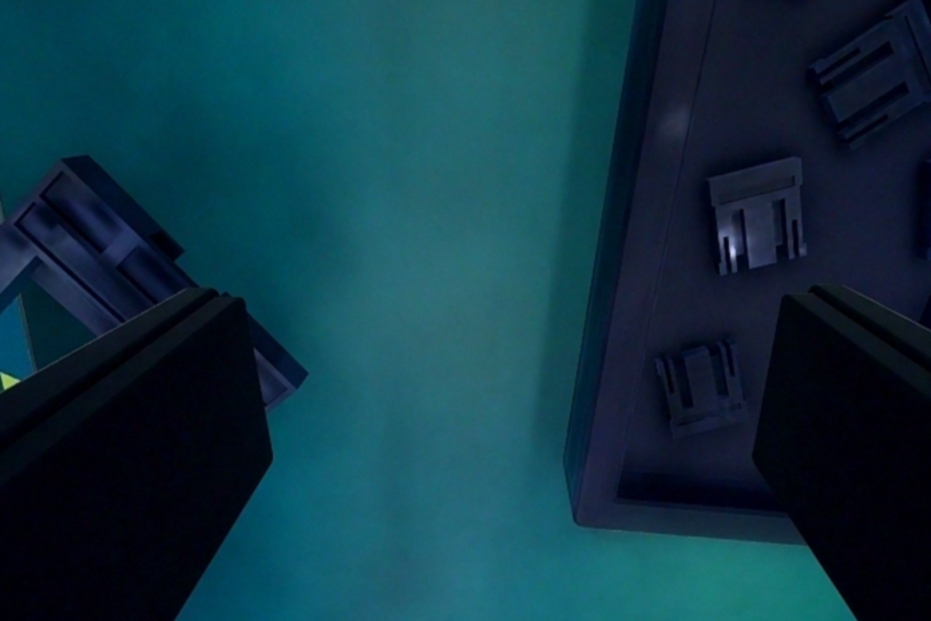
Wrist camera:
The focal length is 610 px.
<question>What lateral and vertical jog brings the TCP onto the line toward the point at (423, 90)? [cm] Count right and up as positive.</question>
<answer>(-1.9, 3.2)</answer>
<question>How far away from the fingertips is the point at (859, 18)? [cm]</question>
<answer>10.6</answer>
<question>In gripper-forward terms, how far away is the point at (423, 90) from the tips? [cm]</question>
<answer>8.1</answer>
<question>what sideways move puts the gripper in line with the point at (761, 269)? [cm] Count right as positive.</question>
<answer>5.7</answer>
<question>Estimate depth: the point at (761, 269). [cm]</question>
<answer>13.8</answer>
